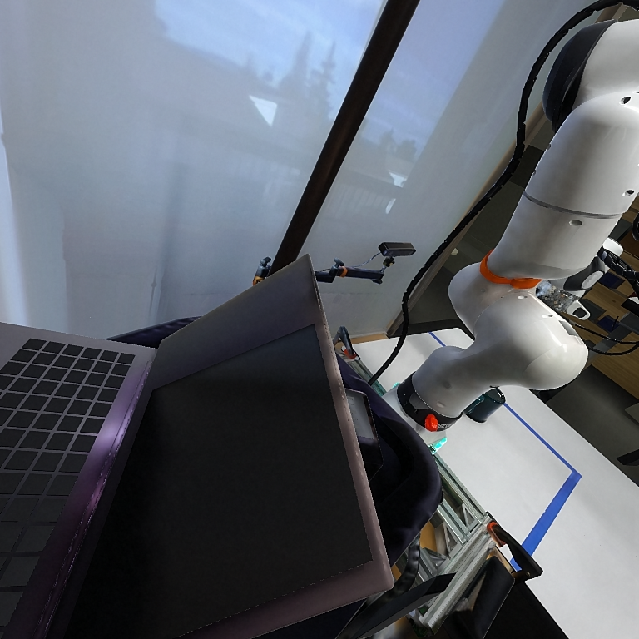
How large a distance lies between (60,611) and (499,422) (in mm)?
1079

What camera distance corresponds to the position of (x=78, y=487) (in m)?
0.257

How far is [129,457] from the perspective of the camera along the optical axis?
0.268 metres

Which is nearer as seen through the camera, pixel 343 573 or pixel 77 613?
pixel 343 573

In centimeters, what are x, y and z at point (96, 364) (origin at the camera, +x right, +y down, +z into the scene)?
(-25.0, 5.1, 35.4)

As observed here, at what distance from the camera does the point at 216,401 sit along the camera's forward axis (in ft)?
0.856

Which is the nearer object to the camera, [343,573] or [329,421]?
[343,573]

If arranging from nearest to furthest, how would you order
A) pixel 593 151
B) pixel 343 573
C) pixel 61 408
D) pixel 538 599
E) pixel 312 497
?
pixel 343 573, pixel 312 497, pixel 61 408, pixel 593 151, pixel 538 599

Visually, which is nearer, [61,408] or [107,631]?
[107,631]

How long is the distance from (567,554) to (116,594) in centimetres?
90.9

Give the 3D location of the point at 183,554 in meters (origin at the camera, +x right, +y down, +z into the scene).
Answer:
(-0.076, 0.132, 0.178)

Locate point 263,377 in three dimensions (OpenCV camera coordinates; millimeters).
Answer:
(-45, 46, 252)

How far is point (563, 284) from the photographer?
0.671m

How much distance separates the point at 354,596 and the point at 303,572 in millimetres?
24

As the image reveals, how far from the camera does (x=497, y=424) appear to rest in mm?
972

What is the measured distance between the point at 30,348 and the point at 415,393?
22.20 inches

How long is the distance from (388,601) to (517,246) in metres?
0.513

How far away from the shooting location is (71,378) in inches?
13.02

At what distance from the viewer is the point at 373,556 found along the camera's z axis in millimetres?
136

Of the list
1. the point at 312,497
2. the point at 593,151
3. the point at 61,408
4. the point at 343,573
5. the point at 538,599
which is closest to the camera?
the point at 343,573

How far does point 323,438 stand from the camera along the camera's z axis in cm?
18.5

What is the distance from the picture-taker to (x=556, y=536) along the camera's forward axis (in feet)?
2.369

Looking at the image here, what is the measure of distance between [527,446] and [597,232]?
80.6 cm
